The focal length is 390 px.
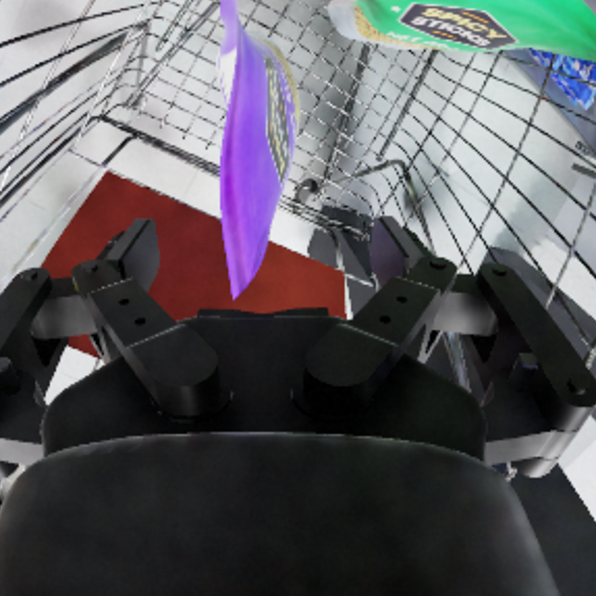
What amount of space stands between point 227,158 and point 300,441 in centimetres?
18.4

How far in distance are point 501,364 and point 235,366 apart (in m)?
0.07

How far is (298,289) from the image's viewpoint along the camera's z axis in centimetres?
37.7

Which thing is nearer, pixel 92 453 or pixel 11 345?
pixel 92 453

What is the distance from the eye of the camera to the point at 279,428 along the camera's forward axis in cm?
6.3

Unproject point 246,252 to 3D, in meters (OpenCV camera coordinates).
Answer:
(-0.033, -0.029, 0.244)

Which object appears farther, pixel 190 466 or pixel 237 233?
pixel 237 233

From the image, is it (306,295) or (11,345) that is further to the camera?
(306,295)

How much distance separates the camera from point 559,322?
0.89 metres

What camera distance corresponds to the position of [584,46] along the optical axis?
0.17 meters

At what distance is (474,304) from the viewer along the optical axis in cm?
10.6

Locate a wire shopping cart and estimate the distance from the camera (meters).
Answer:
(113, 210), 0.298 meters

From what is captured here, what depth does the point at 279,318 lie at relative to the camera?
8.9cm

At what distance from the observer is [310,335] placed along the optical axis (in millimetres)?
84

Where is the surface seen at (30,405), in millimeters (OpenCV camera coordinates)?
(-54, 26, 67)

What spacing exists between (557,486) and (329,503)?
512mm

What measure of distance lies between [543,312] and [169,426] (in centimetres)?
8.8

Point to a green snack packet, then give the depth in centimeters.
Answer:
(472, 17), 19.0 centimeters

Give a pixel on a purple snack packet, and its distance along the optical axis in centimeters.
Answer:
[241,67], 16.6 centimeters

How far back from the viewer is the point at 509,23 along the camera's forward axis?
0.18 metres
